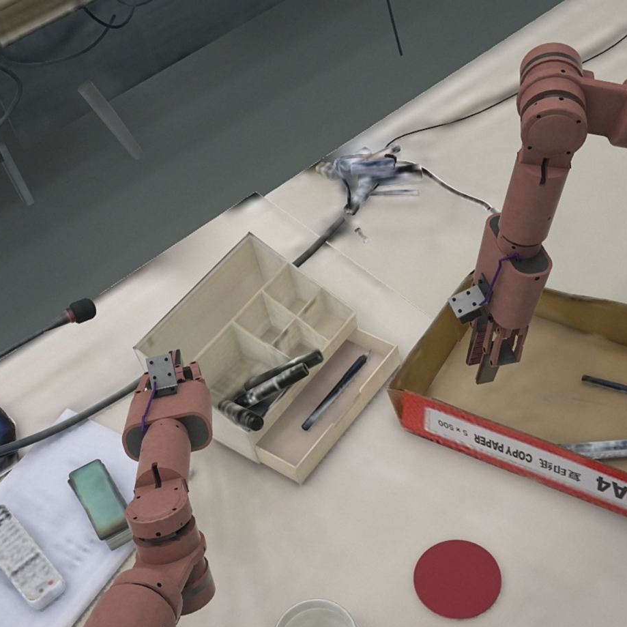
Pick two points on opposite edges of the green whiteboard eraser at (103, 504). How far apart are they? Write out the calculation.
Actual size ≈ 4.6 cm
Edge pixels: (86, 514), (122, 494)
Apparent size = √((122 − 86)² + (514 − 494)²) = 41 px
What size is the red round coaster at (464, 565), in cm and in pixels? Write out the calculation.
Actual size ≈ 9.1 cm
Edge pixels: (413, 579), (501, 579)
Apparent size = 501 − 413 = 88 px
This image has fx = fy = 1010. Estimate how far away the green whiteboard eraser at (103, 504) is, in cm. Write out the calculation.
Depth = focal length × actual size / apparent size = 1010 × 4.6 / 41 = 113.3 cm
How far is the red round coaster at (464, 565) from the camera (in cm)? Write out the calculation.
Depth = focal length × actual size / apparent size = 1010 × 9.1 / 88 = 104.4 cm
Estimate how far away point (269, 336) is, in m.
1.277
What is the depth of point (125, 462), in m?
1.225
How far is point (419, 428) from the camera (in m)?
1.169
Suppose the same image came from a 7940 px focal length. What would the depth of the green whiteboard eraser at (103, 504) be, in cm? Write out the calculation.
Depth = focal length × actual size / apparent size = 7940 × 4.6 / 41 = 890.8 cm
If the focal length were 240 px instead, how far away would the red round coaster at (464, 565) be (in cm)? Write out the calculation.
Depth = focal length × actual size / apparent size = 240 × 9.1 / 88 = 24.8 cm
